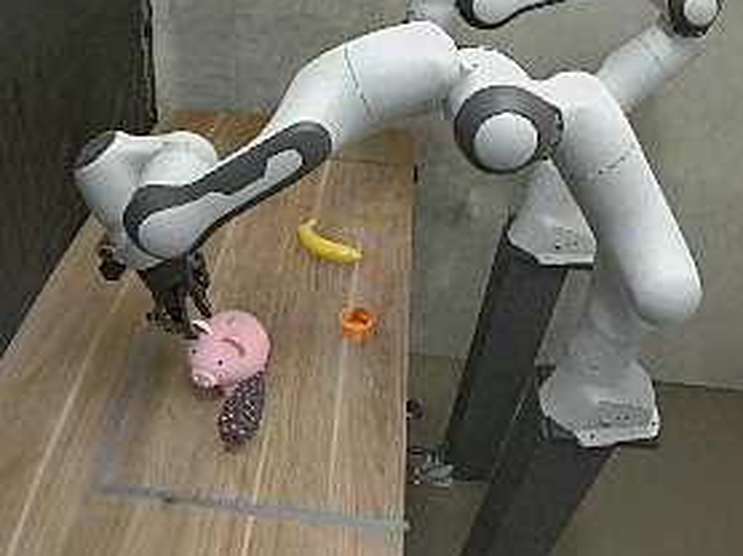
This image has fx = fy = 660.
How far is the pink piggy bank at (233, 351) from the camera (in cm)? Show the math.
True span ≈ 13.0 cm
Edge pixels: (188, 366), (266, 342)
Apparent span = √((266 - 188)² + (366 - 342)²) = 82 px
Distance = focal length × true span / apparent span = 660 × 13.0 / 82 = 104.6 cm
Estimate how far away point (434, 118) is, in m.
1.78
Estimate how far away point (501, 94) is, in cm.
63.8
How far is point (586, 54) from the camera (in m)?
1.63
